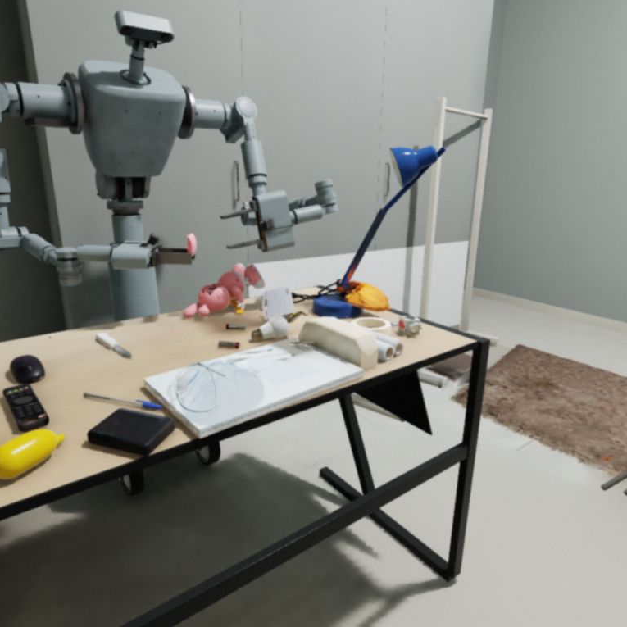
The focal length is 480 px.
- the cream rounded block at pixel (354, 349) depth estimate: 0.98 m
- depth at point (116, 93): 1.35 m
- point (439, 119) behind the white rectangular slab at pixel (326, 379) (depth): 1.58 m
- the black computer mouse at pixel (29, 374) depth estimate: 0.93 m
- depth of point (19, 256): 2.20 m
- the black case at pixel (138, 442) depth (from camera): 0.70 m
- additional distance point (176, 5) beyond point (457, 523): 0.55 m
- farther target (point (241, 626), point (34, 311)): Point (34, 311)
